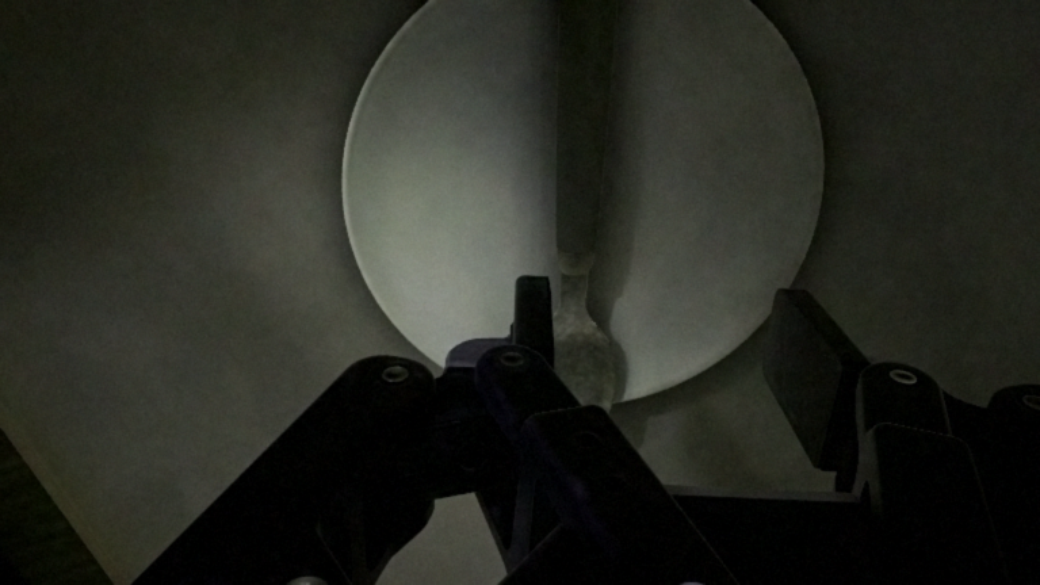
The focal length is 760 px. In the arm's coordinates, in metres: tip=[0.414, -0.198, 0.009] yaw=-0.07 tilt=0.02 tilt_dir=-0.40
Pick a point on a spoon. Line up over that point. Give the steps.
Spoon: at (588, 381)
Where the gripper would land: (619, 218)
Error right in the image ≈ -0.006 m
Error up in the image ≈ -0.053 m
Image right, in the arm's axes = (cos(yaw), sin(yaw)) = (cos(-0.07), sin(-0.07)) = (0.998, -0.070)
Image up, in the arm's axes = (-sin(yaw), cos(yaw)) = (0.070, 0.998)
Move = error right × image right + error up × image up = -0.006 × (0.998, -0.070) + (-0.053) × (0.070, 0.998) = (-0.010, -0.052) m
New position = tip + move = (0.414, -0.198) + (-0.010, -0.052) = (0.404, -0.250) m
Length of the move = √((-0.010)² + (-0.052)²) = 0.053 m
Lined up already (within 0.02 m)? 0.053 ≥ 0.02, so no
